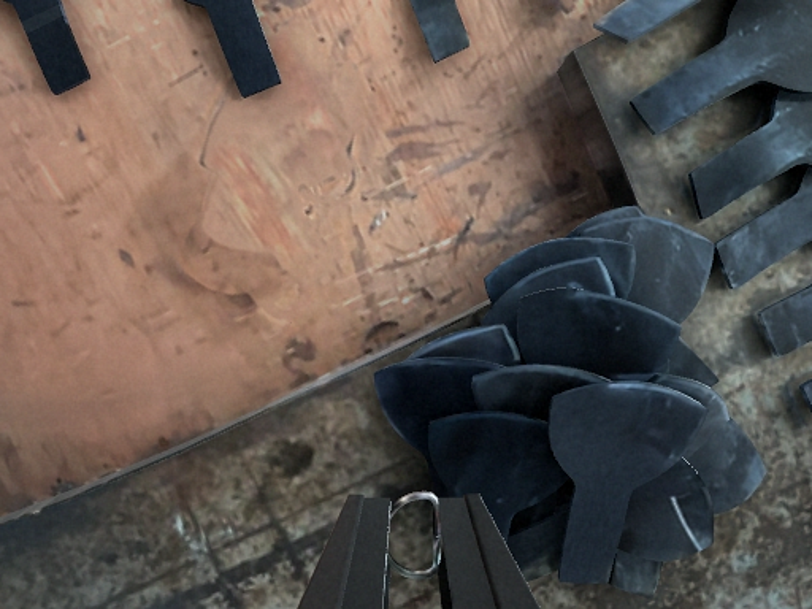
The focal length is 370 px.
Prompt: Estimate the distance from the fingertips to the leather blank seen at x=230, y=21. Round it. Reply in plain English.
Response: approx 21 centimeters

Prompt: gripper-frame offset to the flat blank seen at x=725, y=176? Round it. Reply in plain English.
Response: 13 centimeters to the right, 12 centimeters up and 5 centimeters forward to get there.

